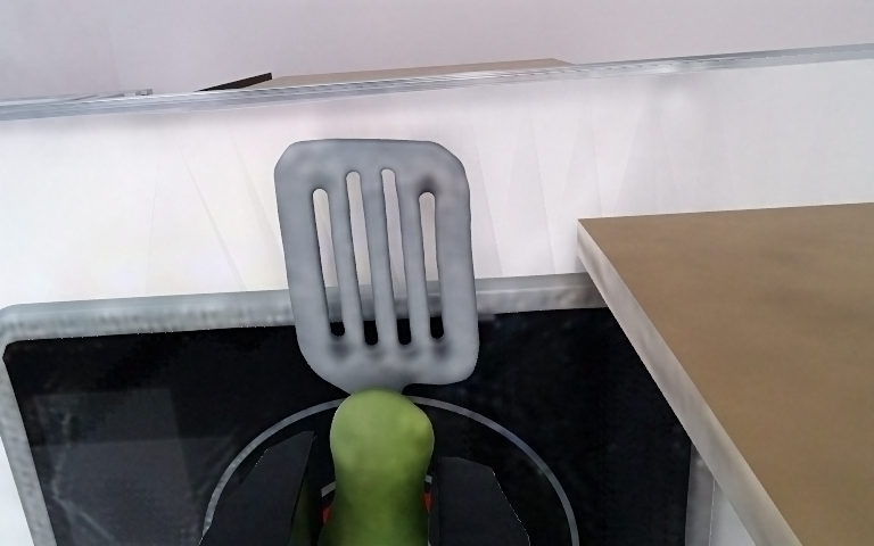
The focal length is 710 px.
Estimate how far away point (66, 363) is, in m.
0.182
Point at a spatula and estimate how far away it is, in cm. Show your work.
Location: (370, 449)
Edge pixels: (299, 347), (478, 335)
Span in pixels = √((478 − 299)² + (347 − 335)²) = 179 px
Real span ≈ 3.3 cm
Depth = focal length × real span / span in pixels = 710 × 3.3 / 179 = 13.1 cm
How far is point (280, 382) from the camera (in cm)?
18.4
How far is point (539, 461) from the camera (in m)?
0.191
